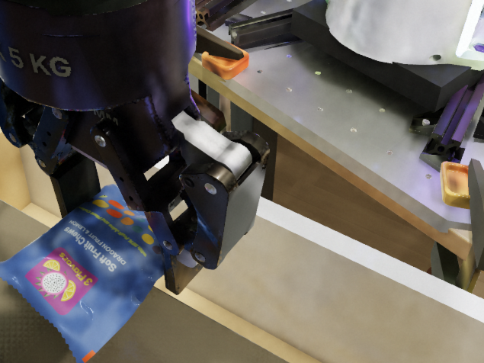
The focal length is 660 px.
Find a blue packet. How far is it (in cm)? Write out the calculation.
Position in the image: (72, 271)
Edges: (52, 226), (133, 313)
Apparent size = √((133 - 52)² + (313 - 226)²) = 119 px
True size ≈ 5.9 cm
Depth = focal length · true size / apparent size = 660 · 5.9 / 119 = 32.7 cm
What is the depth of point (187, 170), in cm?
23.8
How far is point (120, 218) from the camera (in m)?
0.326
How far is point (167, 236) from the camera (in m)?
0.276
